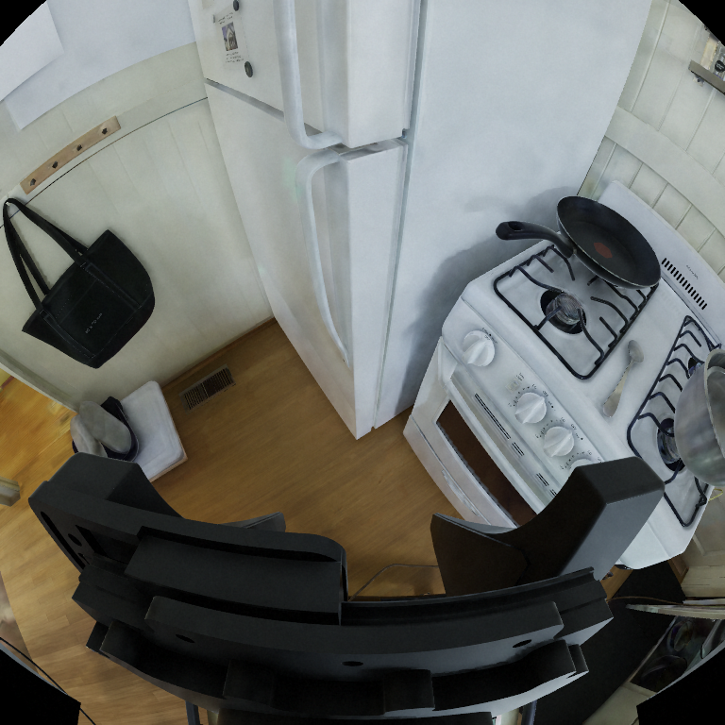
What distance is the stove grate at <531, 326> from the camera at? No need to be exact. 0.48 m
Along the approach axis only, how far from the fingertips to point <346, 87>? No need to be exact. 0.21 m
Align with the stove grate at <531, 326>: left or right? Right
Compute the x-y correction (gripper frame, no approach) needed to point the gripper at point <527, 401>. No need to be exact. 0.26 m to the right, then 0.11 m down
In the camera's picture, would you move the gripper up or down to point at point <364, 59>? Up
